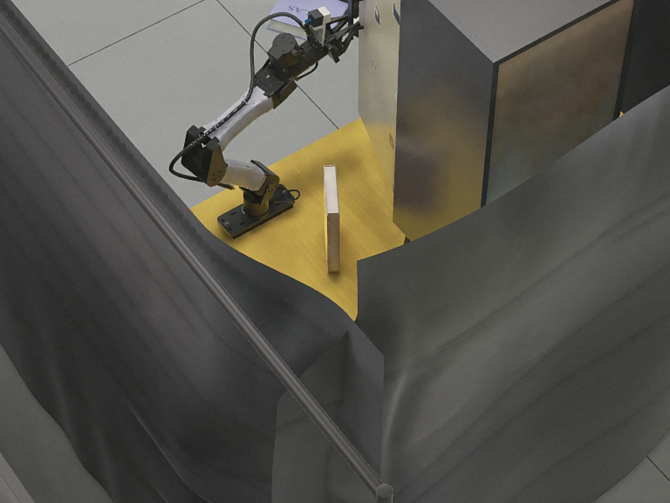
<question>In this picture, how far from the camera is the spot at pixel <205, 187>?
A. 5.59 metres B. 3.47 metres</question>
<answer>A</answer>
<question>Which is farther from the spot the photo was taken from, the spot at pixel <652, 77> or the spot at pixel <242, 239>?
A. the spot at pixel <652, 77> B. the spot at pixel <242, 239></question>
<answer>A</answer>
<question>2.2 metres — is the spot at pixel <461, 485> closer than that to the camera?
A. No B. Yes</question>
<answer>A</answer>
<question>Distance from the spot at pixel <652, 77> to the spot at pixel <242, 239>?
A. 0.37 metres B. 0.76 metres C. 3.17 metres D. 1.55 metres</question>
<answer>D</answer>
